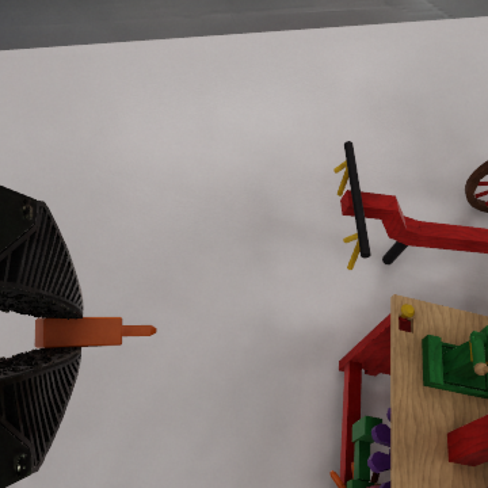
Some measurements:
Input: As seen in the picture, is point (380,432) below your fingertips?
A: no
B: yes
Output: B: yes
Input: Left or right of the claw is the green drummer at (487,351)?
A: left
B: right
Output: B: right
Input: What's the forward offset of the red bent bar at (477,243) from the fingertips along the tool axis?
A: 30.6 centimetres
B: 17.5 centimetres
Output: A: 30.6 centimetres
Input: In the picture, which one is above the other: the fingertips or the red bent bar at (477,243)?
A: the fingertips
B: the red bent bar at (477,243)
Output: B: the red bent bar at (477,243)
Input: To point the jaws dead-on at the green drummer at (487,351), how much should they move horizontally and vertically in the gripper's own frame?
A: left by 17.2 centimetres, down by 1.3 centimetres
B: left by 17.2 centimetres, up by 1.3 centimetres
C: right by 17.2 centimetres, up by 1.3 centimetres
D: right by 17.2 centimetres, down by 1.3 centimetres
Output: D: right by 17.2 centimetres, down by 1.3 centimetres
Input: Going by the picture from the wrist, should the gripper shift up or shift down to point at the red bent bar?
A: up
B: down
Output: A: up
